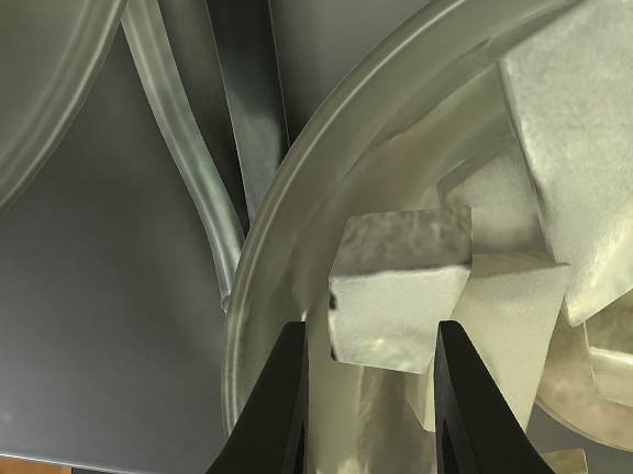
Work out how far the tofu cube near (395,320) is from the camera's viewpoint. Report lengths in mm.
About 170 mm.

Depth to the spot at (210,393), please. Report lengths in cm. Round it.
24 cm.

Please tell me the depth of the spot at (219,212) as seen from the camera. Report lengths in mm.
It's about 213 mm away.

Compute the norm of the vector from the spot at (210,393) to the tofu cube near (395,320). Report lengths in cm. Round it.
My estimate is 9 cm.

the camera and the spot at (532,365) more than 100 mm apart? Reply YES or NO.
YES

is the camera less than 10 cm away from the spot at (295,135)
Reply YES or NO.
NO

